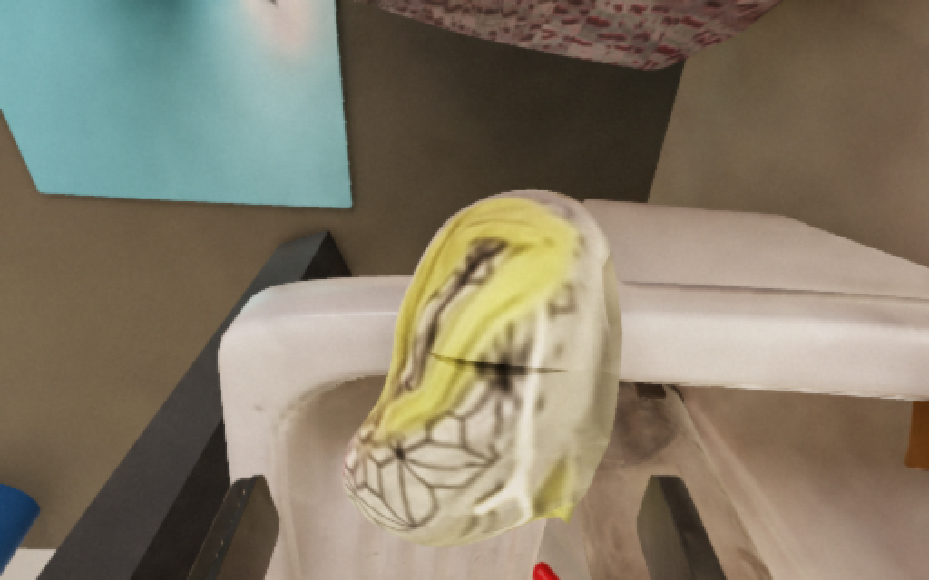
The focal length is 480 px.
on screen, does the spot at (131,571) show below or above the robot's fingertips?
Below.

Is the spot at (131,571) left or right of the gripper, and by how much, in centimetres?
Left: 28.3 cm.

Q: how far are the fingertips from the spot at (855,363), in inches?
5.7 in.

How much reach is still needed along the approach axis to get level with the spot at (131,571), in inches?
5.3 in.

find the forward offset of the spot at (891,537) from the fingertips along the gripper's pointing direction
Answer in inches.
4.6 in.

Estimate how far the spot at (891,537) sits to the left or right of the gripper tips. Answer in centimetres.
Right: 31.3 cm.

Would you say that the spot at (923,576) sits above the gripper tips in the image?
No.

